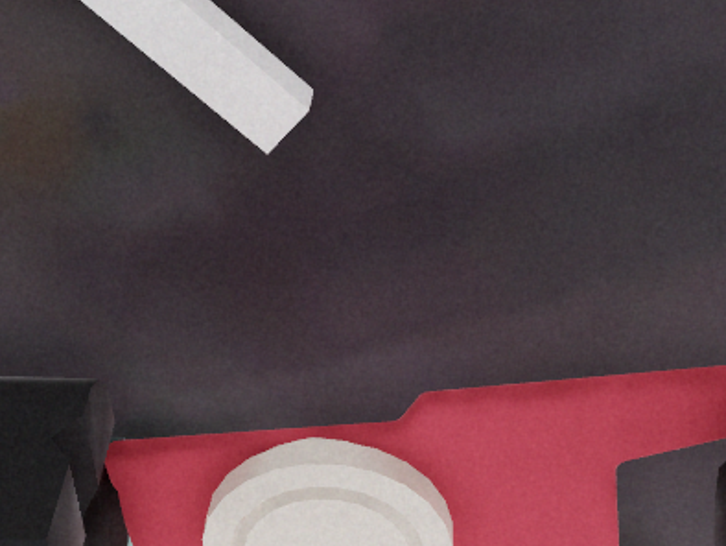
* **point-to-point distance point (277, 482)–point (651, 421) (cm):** 2.6
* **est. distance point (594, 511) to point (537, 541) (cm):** 0.5
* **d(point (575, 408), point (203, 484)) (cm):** 2.7
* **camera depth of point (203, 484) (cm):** 10.5
